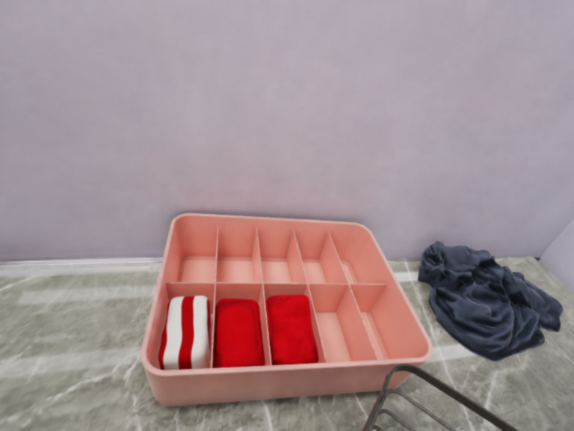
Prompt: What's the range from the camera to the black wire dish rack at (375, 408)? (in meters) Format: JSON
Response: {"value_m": 0.247}

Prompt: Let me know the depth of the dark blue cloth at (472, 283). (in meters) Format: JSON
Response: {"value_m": 0.488}

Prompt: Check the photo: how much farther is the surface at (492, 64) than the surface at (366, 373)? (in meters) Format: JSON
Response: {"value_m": 0.067}

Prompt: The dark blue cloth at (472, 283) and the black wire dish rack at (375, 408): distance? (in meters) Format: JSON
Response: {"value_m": 0.331}

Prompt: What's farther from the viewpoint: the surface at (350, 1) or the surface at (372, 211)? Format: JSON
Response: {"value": "surface at (372, 211)"}

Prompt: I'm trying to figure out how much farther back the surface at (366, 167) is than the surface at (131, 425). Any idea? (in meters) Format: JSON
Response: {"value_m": 0.152}

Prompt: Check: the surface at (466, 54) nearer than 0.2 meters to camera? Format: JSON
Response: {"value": false}

